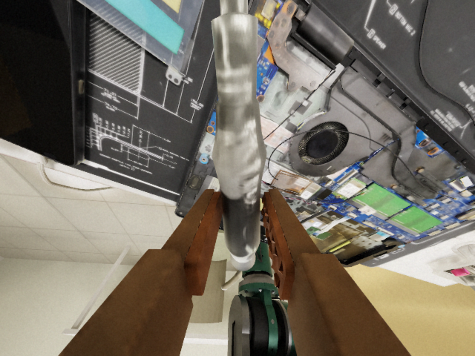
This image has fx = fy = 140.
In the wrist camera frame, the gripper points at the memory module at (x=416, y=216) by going down.
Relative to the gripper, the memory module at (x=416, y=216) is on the right.
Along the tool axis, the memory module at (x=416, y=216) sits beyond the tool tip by 10 cm.
